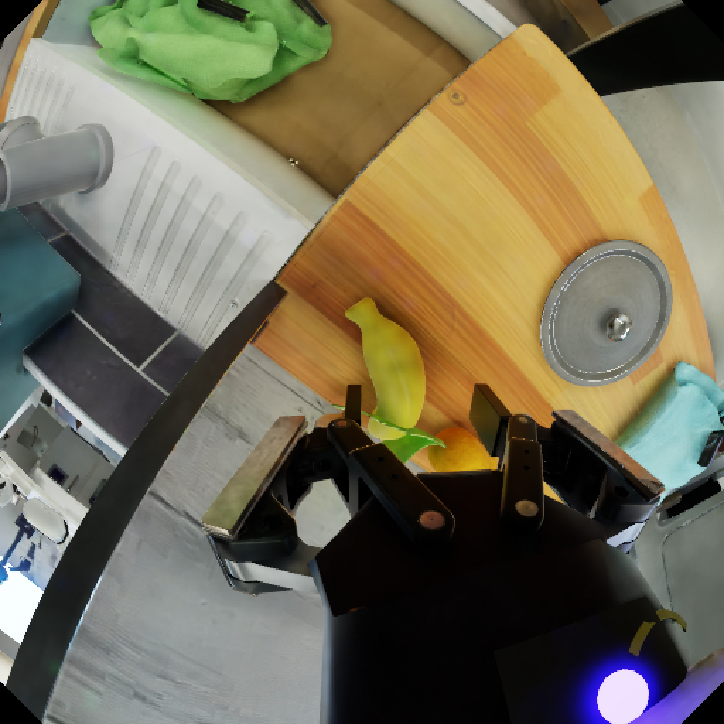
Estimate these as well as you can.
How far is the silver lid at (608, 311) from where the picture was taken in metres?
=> about 0.155 metres
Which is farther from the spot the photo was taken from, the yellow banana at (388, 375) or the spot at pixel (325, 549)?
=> the yellow banana at (388, 375)
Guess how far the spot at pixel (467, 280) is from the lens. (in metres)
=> about 0.165 metres
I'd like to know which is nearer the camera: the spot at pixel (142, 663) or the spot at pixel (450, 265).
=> the spot at pixel (142, 663)
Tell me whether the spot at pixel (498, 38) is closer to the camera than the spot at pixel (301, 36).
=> yes
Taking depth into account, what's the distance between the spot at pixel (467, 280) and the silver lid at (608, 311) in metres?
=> about 0.090 metres
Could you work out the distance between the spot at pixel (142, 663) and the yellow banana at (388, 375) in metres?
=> about 0.175 metres
